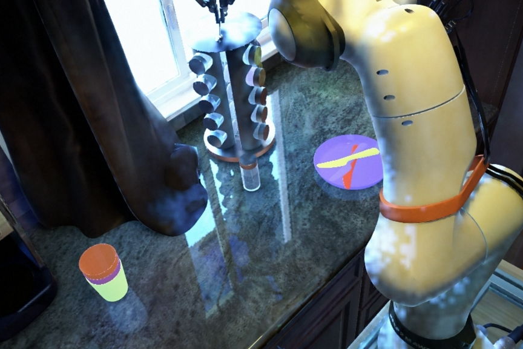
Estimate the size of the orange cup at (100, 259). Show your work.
Real size ≈ 7.7 cm
Edges: (80, 270), (116, 252)
Apparent size = √((116 − 80)² + (270 − 252)²) = 40 px
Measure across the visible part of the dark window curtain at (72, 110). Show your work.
Real size ≈ 30.5 cm
Edges: (4, 141), (137, 83)
Apparent size = √((137 − 4)² + (141 − 83)²) = 145 px
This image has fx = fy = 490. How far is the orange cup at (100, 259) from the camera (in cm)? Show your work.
Depth = focal length × real size / apparent size = 490 × 7.7 / 40 = 94.3 cm
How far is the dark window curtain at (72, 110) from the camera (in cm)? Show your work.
Depth = focal length × real size / apparent size = 490 × 30.5 / 145 = 103.1 cm
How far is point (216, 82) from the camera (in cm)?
115.7
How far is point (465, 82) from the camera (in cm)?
58.5
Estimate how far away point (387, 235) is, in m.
0.60
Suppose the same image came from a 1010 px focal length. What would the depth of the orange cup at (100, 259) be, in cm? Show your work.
Depth = focal length × real size / apparent size = 1010 × 7.7 / 40 = 194.4 cm
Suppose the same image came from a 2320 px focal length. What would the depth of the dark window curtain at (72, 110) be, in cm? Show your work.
Depth = focal length × real size / apparent size = 2320 × 30.5 / 145 = 488.0 cm
